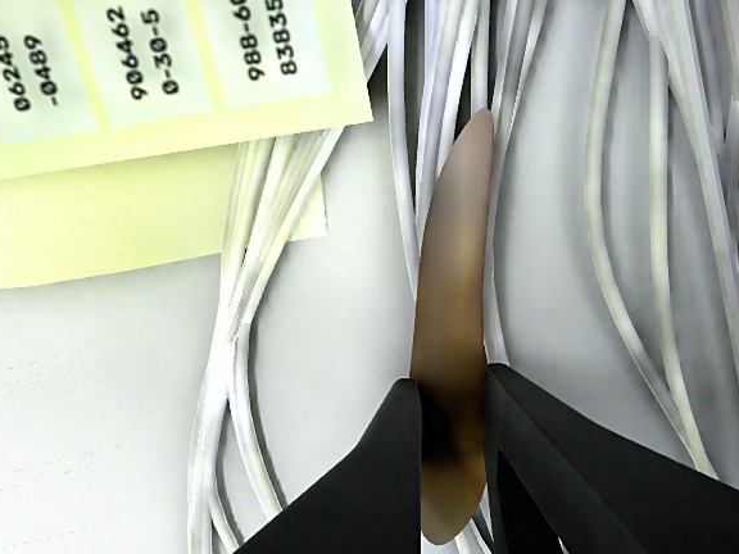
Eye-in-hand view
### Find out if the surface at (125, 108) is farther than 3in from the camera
yes

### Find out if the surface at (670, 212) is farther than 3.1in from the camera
yes

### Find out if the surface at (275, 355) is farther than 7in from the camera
no

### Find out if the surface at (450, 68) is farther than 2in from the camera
yes

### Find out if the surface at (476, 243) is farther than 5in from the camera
no

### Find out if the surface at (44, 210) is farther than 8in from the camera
no

